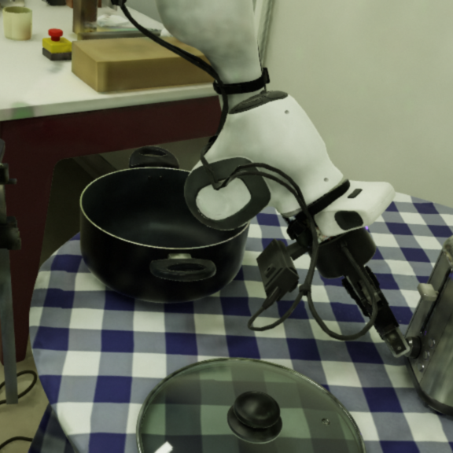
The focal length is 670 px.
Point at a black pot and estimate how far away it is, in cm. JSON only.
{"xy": [167, 250], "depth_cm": 85.8}
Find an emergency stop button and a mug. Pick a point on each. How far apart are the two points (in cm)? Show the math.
Emergency stop button: pixel (59, 50), depth ≈ 182.3 cm
Mug: pixel (16, 22), depth ≈ 192.6 cm
Difference across the image ≈ 18.0 cm
Depth difference = 192.6 − 182.3 = 10.3 cm
Straight-line distance = √(difference across the image² + depth difference²) = √(18.0² + 10.3²) = 20.7 cm
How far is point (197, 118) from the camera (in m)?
1.826
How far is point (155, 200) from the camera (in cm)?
108.9
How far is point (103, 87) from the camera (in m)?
1.655
